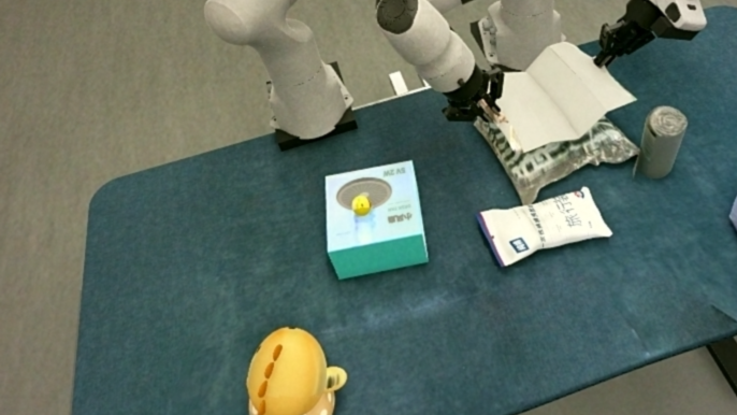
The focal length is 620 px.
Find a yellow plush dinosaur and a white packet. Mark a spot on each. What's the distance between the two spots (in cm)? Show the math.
Yellow plush dinosaur: at (284, 402), depth: about 81.3 cm
White packet: at (533, 222), depth: about 107.4 cm
Offset across the image: about 42.8 cm
Depth offset = 107.4 - 81.3 = 26.1 cm
Distance = sqrt(offset across the image^2 + depth offset^2) = sqrt(42.8^2 + 26.1^2) = 50.1 cm
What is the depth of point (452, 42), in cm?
94.9
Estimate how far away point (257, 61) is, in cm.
271.6
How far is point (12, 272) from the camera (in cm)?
214.3
